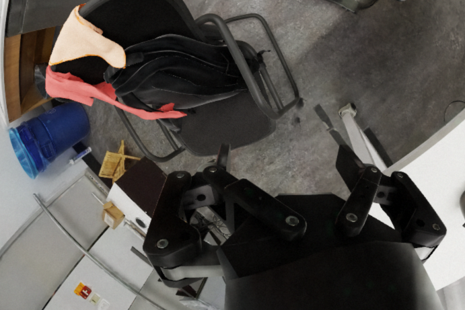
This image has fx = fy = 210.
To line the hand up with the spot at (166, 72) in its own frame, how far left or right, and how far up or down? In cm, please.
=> Left: 23.7 cm and up: 3.6 cm
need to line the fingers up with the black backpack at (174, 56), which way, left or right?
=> Left
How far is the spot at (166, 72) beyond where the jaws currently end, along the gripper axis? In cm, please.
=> Approximately 35.3 cm
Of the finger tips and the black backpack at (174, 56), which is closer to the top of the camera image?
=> The black backpack at (174, 56)
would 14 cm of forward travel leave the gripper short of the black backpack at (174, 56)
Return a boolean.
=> True
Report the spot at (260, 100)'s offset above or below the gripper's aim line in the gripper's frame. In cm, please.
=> Down: 6.1 cm
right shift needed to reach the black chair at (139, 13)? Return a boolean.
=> False
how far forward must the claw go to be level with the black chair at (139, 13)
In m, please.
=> Approximately 0.293 m
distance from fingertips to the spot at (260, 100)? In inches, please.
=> Approximately 17.0 in
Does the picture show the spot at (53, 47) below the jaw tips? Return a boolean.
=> False
